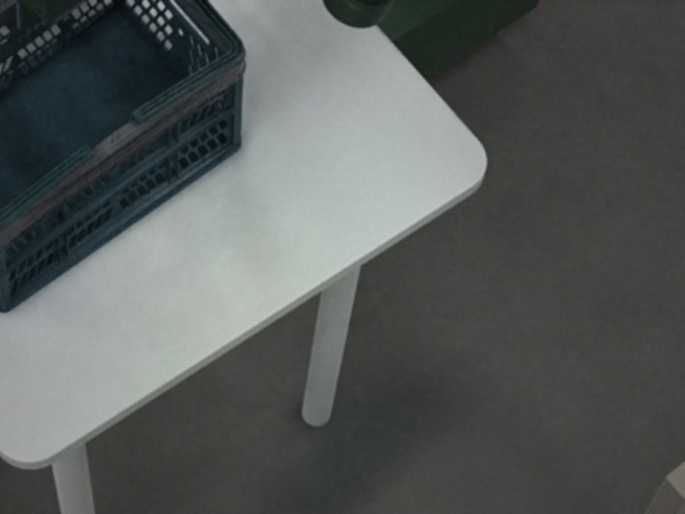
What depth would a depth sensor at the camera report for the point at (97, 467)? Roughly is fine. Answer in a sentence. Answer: The point at (97, 467) sits about 2.5m away.
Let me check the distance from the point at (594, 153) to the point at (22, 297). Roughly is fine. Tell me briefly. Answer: Just about 1.2m.
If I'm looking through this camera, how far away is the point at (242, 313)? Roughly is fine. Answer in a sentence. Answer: The depth is 1.8m.
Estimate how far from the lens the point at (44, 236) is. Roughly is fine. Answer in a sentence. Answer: It's about 1.7m away.
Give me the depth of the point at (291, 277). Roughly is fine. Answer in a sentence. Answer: It's 1.8m away.
